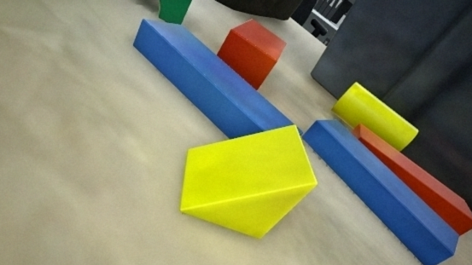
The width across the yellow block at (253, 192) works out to 4.0 cm.
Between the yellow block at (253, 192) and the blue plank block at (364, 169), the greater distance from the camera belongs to the blue plank block.
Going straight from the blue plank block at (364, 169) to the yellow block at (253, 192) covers 9.5 cm.
